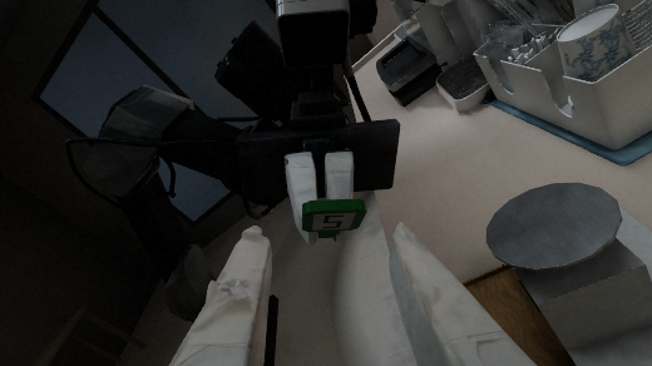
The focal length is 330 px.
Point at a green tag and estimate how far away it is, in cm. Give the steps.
Location: (334, 211)
Endpoints: (302, 219), (363, 217)
Size in pixels = √((363 − 302)² + (219 − 217)²) = 61 px
Real size ≈ 2.6 cm
Depth = focal length × real size / size in pixels = 330 × 2.6 / 61 = 14.1 cm
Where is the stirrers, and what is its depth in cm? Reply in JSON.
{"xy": [528, 5], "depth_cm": 49.0}
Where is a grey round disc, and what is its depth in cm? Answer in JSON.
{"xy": [588, 226], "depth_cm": 21.1}
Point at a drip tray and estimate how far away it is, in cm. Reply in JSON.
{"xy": [454, 85], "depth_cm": 71.0}
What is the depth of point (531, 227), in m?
0.24
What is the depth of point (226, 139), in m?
0.35
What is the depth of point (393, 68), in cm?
97.6
